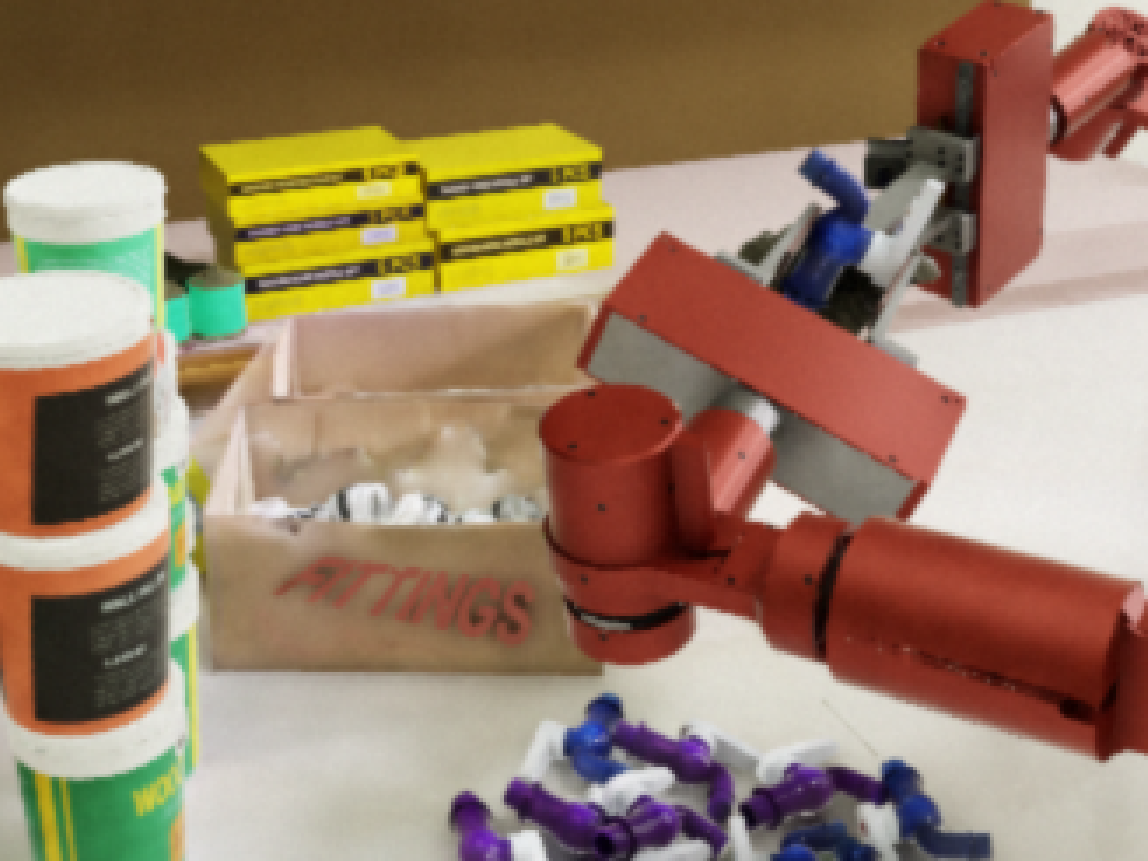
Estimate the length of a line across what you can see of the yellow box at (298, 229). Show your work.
True span ≈ 22.1 cm
Opposite edges: (206, 229), (422, 229)
Apparent span = 422 − 206 = 216 px
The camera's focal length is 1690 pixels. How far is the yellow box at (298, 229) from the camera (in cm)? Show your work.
Depth = focal length × true span ÷ apparent span = 1690 × 22.1 ÷ 216 = 172.9 cm
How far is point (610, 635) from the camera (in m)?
0.638
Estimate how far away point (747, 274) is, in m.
0.818
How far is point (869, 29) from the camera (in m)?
2.216
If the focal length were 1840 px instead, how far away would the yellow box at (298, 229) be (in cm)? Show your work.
Depth = focal length × true span ÷ apparent span = 1840 × 22.1 ÷ 216 = 188.3 cm
